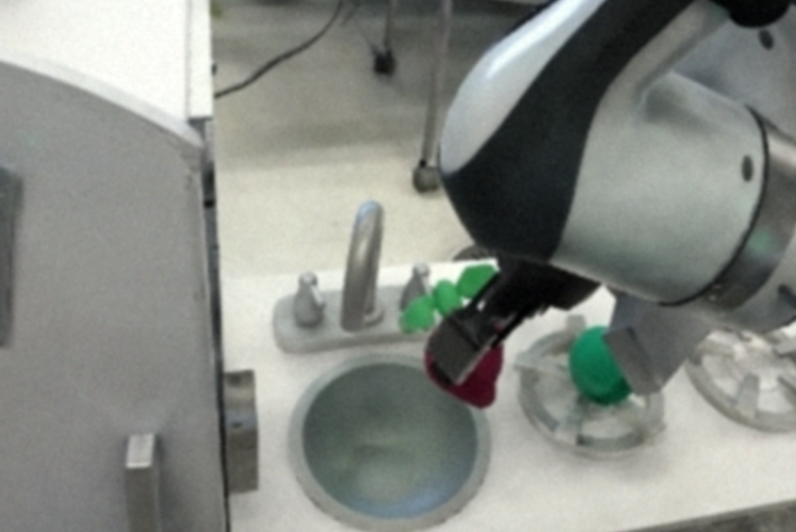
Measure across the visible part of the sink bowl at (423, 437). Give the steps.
Real size ≈ 16.1 cm
Opposite edges: (312, 383), (460, 508)
Size in the image = √((460 - 312)² + (508 - 383)²) = 194 px
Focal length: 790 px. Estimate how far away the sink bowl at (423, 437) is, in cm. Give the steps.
Distance = focal length × real size / size in the image = 790 × 16.1 / 194 = 65.6 cm
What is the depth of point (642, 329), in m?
0.424
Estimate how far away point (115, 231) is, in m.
0.293
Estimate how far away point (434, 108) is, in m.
1.544
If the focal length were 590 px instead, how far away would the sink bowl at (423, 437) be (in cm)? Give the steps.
Distance = focal length × real size / size in the image = 590 × 16.1 / 194 = 49.0 cm
